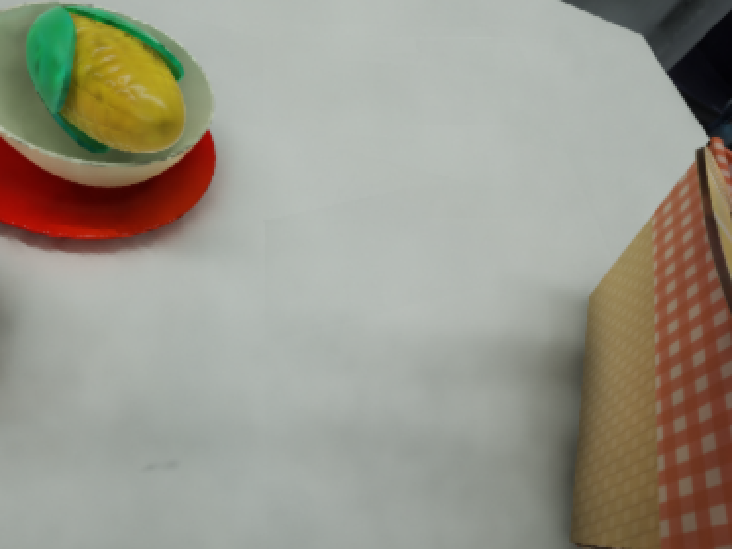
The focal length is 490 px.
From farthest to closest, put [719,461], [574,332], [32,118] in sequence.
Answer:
[574,332]
[32,118]
[719,461]

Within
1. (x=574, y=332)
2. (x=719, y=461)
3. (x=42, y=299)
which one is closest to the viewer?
(x=719, y=461)

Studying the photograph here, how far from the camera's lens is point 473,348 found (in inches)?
9.20

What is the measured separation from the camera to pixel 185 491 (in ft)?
0.505

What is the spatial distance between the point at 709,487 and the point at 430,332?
0.116 meters

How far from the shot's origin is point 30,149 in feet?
0.506

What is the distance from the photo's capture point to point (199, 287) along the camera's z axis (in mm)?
193

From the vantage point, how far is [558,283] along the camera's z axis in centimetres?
28.5

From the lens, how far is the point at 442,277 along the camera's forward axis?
9.84 inches

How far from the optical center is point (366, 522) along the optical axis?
17.1 centimetres

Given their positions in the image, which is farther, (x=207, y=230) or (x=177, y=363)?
(x=207, y=230)

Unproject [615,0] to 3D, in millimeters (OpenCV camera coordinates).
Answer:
(338, -370, 677)

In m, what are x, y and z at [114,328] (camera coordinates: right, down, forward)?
(-0.089, 0.019, 0.171)

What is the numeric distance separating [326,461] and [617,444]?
0.378 ft

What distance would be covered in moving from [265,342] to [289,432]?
1.43 inches

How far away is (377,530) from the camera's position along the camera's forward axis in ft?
0.562

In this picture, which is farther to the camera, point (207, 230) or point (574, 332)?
point (574, 332)

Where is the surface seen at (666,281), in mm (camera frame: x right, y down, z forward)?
(127, 3, 210)

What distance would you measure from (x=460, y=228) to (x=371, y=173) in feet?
0.190

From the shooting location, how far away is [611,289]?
0.858ft

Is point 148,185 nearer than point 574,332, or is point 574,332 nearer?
point 148,185

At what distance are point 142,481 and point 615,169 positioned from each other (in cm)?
38.5

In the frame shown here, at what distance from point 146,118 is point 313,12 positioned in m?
0.223
